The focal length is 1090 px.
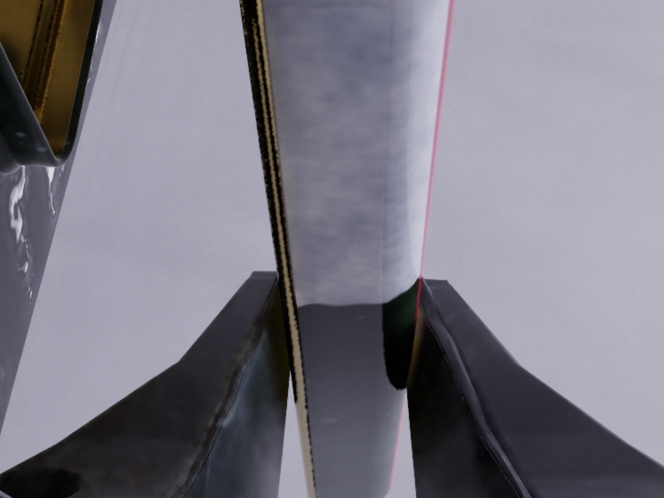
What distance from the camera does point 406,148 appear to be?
94 mm

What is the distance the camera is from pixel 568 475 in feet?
0.276

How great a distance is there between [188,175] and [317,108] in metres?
0.442

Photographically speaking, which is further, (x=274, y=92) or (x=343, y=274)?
(x=343, y=274)

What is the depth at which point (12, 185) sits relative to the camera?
38.4 cm

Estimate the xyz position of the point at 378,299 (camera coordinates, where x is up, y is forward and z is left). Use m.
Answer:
(-0.005, 0.119, -0.005)

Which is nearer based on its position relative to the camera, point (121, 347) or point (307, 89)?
point (307, 89)

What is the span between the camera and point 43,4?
26.2cm

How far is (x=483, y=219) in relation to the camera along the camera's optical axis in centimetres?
51.4

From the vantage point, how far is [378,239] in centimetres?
10.7

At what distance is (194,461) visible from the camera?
0.086 meters

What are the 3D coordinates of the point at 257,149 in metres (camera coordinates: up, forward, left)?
(0.048, 0.533, 0.036)

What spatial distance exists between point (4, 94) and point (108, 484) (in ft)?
0.472

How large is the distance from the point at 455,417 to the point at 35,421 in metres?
0.375

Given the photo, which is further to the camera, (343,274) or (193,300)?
(193,300)

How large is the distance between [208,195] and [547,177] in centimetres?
16.4

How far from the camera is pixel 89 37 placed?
256mm
